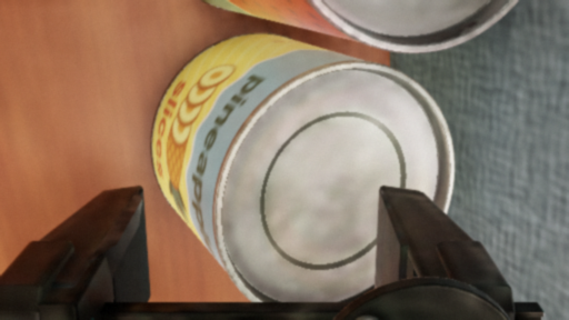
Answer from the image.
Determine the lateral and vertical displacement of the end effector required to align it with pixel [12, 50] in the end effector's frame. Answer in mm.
It's 65 millimeters left and 38 millimeters up.

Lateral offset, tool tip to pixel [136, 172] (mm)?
39 millimeters left, approximately.

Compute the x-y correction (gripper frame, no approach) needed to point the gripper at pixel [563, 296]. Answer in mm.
Shift 78 millimeters right and 23 millimeters down.

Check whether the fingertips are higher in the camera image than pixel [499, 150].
No.

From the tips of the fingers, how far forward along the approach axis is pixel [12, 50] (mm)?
30 millimeters along the approach axis.

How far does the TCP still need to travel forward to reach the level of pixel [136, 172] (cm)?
Close to 4.3 centimeters.

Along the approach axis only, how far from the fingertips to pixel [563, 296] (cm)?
1.3 centimeters forward.

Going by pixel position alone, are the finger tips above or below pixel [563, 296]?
The finger tips appear above pixel [563, 296] in the picture.

